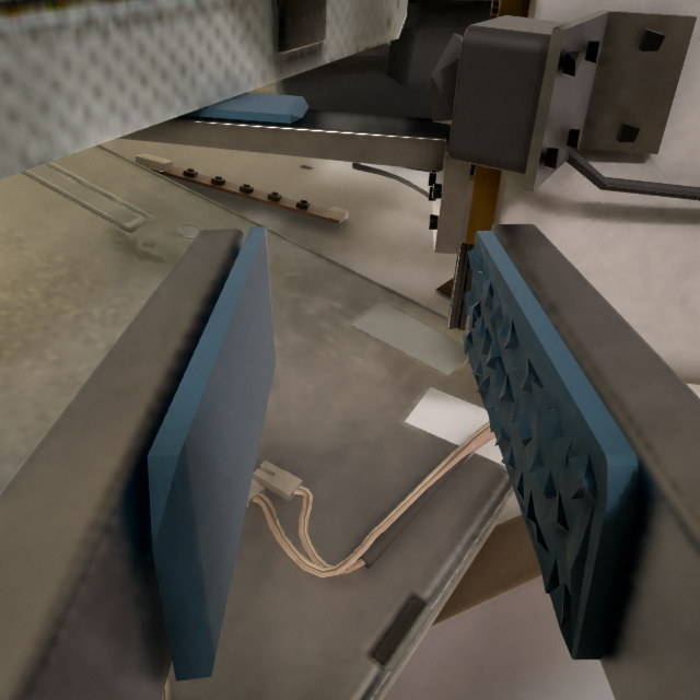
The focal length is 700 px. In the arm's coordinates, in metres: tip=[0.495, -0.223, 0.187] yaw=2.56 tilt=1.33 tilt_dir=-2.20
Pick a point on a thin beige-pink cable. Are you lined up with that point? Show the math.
Thin beige-pink cable: pixel (376, 532)
Where the gripper would land, going straight down: (297, 668)
Gap right in the picture ≈ 0.019 m
Gap up in the picture ≈ 0.034 m
Picture right, in the arm's axes = (cos(yaw), sin(yaw)) = (cos(2.56), sin(2.56)) = (-0.836, 0.549)
Picture up, in the arm's axes = (-sin(yaw), cos(yaw)) = (-0.549, -0.836)
Move = gap right × picture right + gap up × picture up = 0.019 × (-0.836, 0.549) + 0.034 × (-0.549, -0.836) = (-0.035, -0.018) m
New position = tip + move = (0.495, -0.223) + (-0.035, -0.018) = (0.460, -0.241) m
Length of the move = √((-0.035)² + (-0.018)²) = 0.039 m
Lined up (within 0.02 m)? 0.039 ≥ 0.02, so no
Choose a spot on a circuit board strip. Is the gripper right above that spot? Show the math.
Circuit board strip: pixel (151, 162)
Where the gripper would land, going straight down: (297, 668)
Gap right in the picture ≈ -0.084 m
Gap up in the picture ≈ 0.250 m
Picture right, in the arm's axes = (cos(yaw), sin(yaw)) = (cos(2.56), sin(2.56)) = (-0.836, 0.549)
Picture up, in the arm's axes = (-sin(yaw), cos(yaw)) = (-0.549, -0.836)
Move = gap right × picture right + gap up × picture up = -0.084 × (-0.836, 0.549) + 0.250 × (-0.549, -0.836) = (-0.067, -0.255) m
New position = tip + move = (0.495, -0.223) + (-0.067, -0.255) = (0.428, -0.478) m
Length of the move = √((-0.067)² + (-0.255)²) = 0.264 m
Lined up (within 0.02 m)? 0.264 ≥ 0.02, so no
